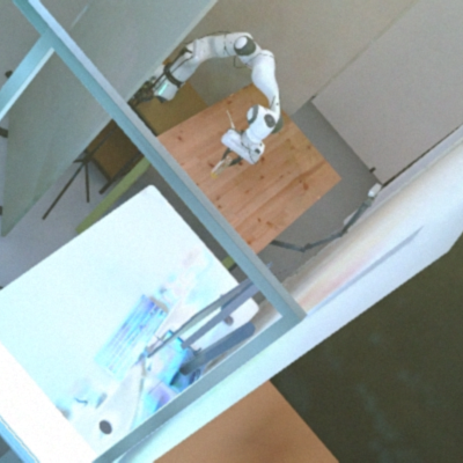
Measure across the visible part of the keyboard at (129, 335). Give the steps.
Real size ~ 13.5 cm
Edge pixels: (117, 327), (144, 347)
Apparent size = sqrt((144 - 117)**2 + (347 - 327)**2) = 34 px
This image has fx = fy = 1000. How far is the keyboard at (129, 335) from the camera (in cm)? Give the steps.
Distance from the camera = focal length * real size / apparent size = 1000 * 13.5 / 34 = 397.1 cm
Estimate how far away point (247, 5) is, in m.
5.522
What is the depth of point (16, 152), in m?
4.989
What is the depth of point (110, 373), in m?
3.788
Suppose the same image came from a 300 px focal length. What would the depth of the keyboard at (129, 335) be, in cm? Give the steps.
Distance from the camera = focal length * real size / apparent size = 300 * 13.5 / 34 = 119.1 cm
